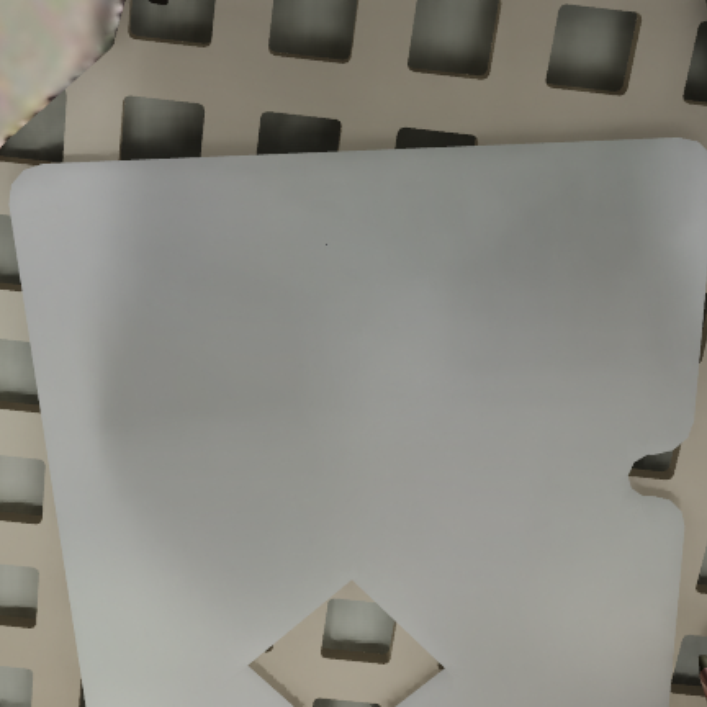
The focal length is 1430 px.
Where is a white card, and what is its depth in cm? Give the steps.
Position in the image: (396, 347)
Endpoints: (42, 422), (693, 422)
Size in pixels = 693 - 42 = 651 px
Real size ≈ 7.1 cm
Distance from the camera = focal length · real size / size in pixels = 1430 · 7.1 / 651 = 15.6 cm
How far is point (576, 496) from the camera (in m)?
0.16
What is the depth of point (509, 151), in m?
0.15
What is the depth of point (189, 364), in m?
0.15
